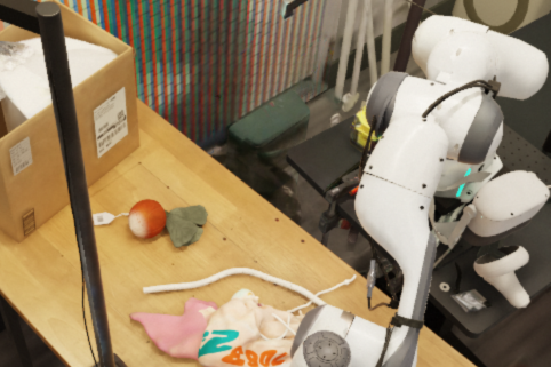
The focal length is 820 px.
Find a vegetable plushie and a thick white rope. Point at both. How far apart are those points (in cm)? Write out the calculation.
Vegetable plushie: pixel (142, 216), depth ≈ 178.0 cm
Thick white rope: pixel (158, 288), depth ≈ 172.1 cm
Offset across the image ≈ 15.4 cm
Depth offset = 178.0 - 172.1 = 5.9 cm
Distance = √(offset across the image² + depth offset²) = √(15.4² + 5.9²) = 16.5 cm
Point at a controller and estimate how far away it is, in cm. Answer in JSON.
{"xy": [503, 276], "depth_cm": 163.3}
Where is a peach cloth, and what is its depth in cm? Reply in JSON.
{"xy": [241, 353], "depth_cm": 157.0}
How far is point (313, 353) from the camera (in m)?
1.180
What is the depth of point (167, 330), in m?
1.644
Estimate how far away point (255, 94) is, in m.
3.030
